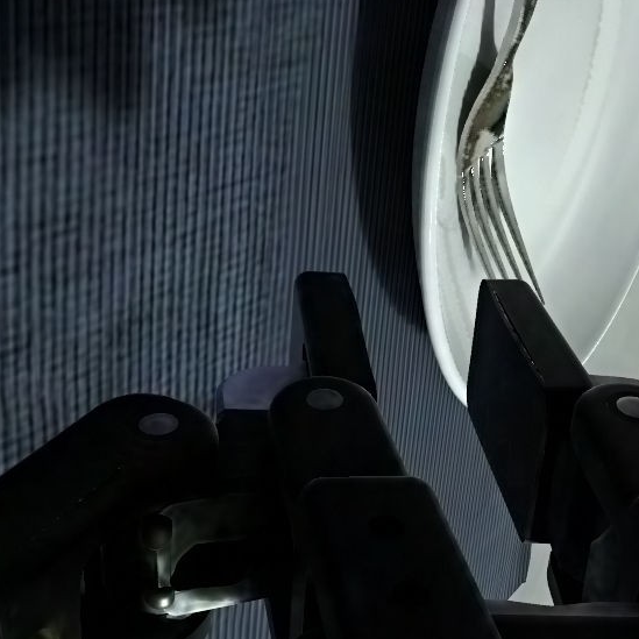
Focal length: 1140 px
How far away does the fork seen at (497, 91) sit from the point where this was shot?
283 mm

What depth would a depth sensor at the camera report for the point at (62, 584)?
101 mm

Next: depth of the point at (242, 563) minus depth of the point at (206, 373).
-113 mm

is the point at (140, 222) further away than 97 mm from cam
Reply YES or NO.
YES

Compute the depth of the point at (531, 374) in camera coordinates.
142 mm

